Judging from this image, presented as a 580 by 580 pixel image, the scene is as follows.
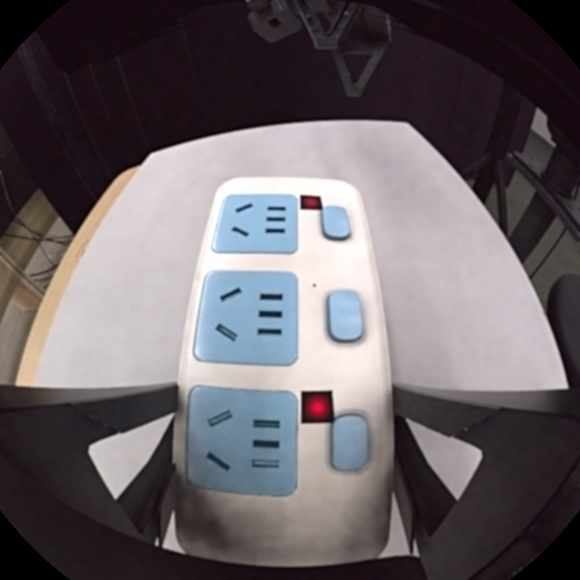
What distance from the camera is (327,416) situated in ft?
0.225

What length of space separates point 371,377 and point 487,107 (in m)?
1.692

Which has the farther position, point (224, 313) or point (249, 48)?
point (249, 48)

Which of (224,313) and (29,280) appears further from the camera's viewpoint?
(29,280)

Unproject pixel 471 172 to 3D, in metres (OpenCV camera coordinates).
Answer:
(0.952, -0.615, 0.973)

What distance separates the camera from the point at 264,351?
0.253ft

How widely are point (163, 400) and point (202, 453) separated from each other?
0.067 ft

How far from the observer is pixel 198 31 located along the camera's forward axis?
1.885 feet

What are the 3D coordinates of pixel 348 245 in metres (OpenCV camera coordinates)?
(0.023, -0.018, 0.097)

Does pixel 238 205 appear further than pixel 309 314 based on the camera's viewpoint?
Yes

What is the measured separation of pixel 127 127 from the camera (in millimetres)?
927

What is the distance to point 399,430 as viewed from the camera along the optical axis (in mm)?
71

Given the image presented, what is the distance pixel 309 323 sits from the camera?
0.269 feet

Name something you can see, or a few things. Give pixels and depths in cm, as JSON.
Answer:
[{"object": "power strip", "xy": [245, 420], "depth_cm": 6.7}]

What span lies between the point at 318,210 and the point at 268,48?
1.124 metres

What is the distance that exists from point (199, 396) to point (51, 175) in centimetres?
165.0

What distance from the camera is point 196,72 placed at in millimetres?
742

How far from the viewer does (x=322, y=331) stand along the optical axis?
81mm
